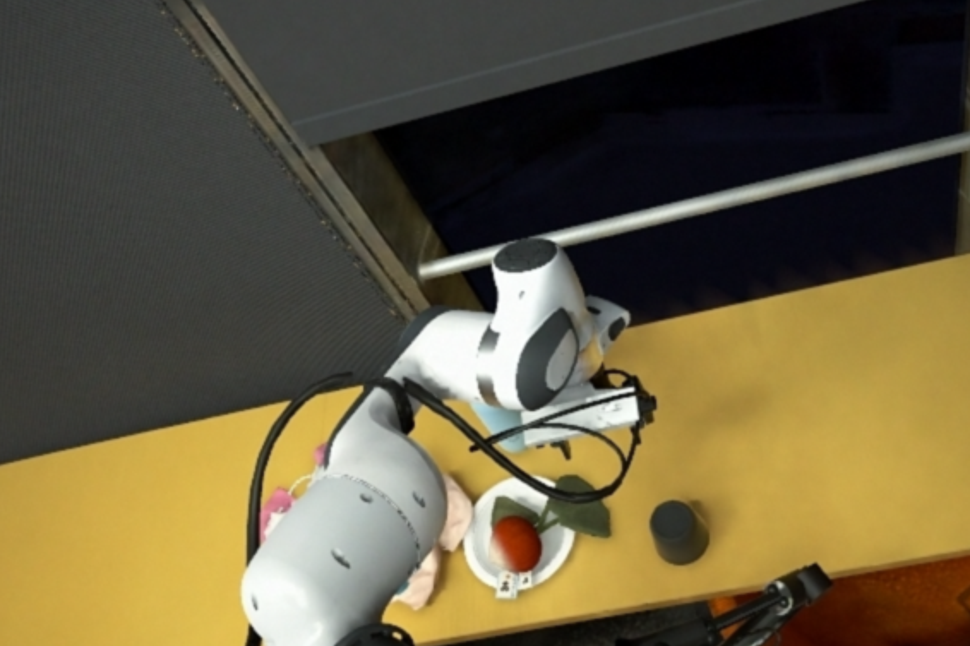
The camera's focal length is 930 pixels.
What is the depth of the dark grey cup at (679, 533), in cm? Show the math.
Physical span: about 9.3 cm
Edges: (679, 500), (679, 565)
Span in pixels = 565 - 500 = 65 px
Depth = focal length * physical span / span in pixels = 930 * 9.3 / 65 = 133.1 cm
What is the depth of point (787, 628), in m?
1.504
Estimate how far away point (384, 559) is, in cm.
71.0
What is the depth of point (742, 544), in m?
1.298
